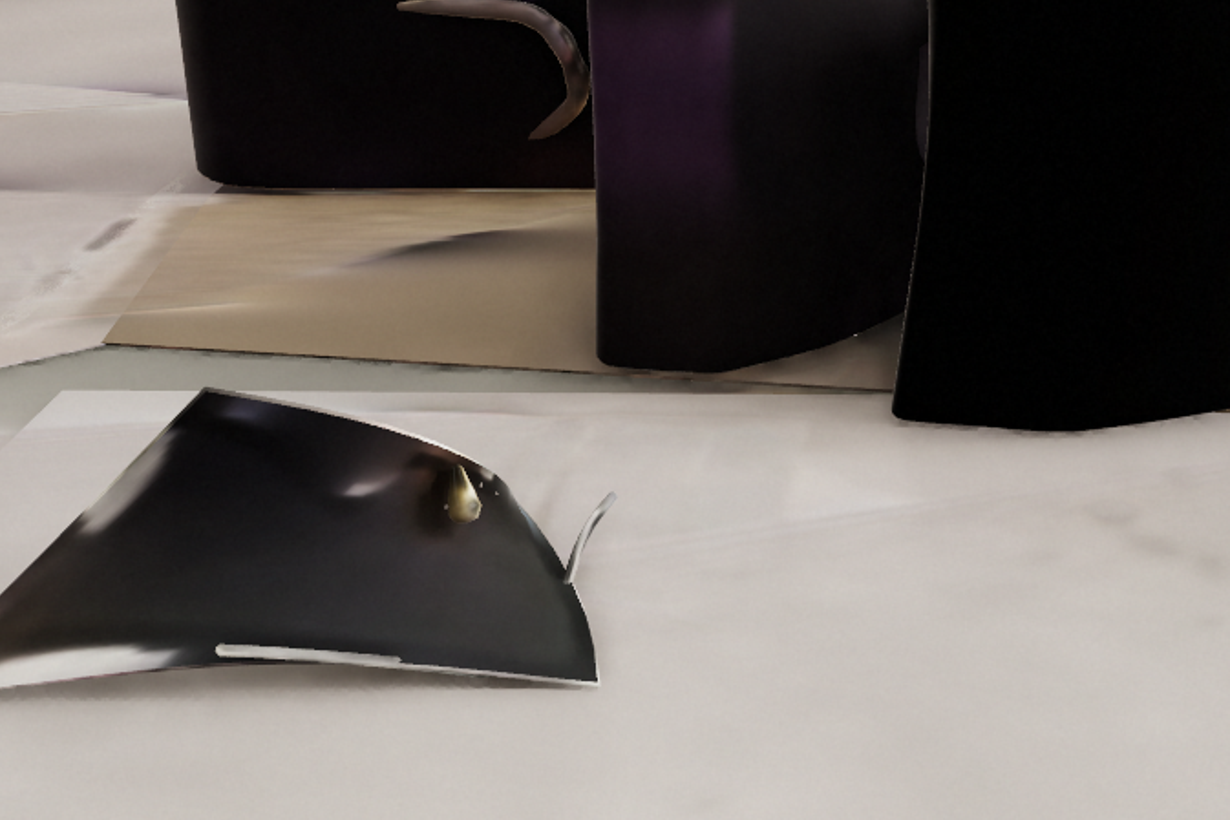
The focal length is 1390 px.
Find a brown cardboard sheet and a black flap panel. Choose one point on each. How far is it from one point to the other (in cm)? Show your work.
Brown cardboard sheet: at (536, 302), depth: about 91.1 cm
Black flap panel: at (225, 546), depth: about 55.1 cm
Difference in the image plane: about 16.6 cm
Depth difference = 91.1 - 55.1 = 36.0 cm
Total distance = sqrt(difference in the image plane^2 + depth difference^2) = sqrt(16.6^2 + 36.0^2) = 39.6 cm
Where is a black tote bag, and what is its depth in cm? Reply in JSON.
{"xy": [481, 26], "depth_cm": 111.1}
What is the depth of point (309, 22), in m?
1.14
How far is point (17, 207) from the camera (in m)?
1.21
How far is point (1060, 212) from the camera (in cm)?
65.0
